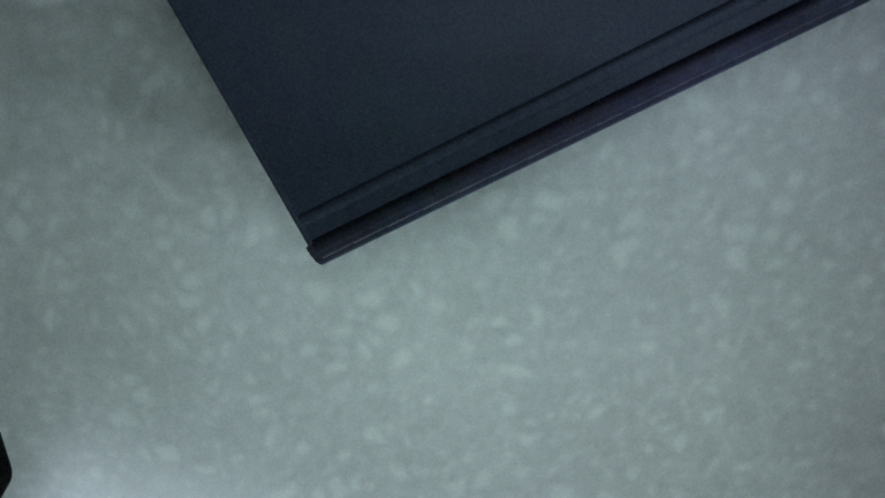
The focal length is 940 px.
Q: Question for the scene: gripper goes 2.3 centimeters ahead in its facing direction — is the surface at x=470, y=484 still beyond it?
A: Yes
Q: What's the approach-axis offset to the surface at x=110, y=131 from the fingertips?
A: 5.6 centimeters
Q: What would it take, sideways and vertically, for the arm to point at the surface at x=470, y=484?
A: 0.3 centimeters to the right, 7.6 centimeters down
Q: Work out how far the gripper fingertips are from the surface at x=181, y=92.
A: 7.0 centimeters
